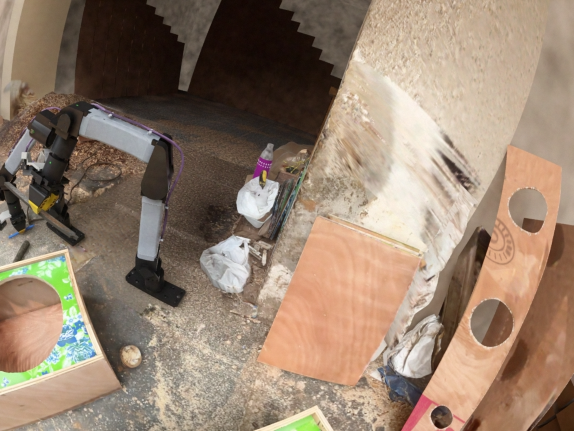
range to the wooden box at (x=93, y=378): 12 in.
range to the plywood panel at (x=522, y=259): 14 in.
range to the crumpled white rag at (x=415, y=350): 24 in.
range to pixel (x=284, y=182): 41 in.
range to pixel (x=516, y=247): 15 in.
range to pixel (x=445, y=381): 16 in.
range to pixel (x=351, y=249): 23 in.
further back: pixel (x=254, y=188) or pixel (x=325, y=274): Pixel (x=254, y=188).
